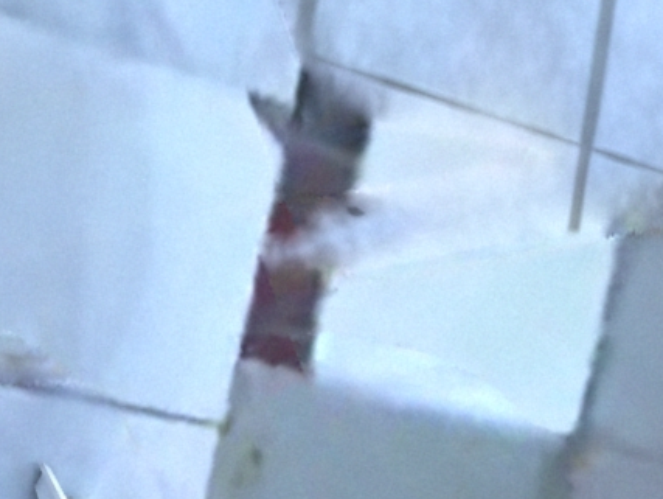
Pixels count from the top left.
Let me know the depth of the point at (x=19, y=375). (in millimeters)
Roughly 982mm
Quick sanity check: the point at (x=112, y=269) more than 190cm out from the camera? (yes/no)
No
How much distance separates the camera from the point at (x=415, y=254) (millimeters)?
Roughly 1143mm
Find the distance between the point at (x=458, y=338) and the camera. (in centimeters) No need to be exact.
Roughly 115cm
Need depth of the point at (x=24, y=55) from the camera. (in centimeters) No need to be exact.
Roughly 101cm
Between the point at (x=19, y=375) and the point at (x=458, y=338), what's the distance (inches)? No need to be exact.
Roughly 17in
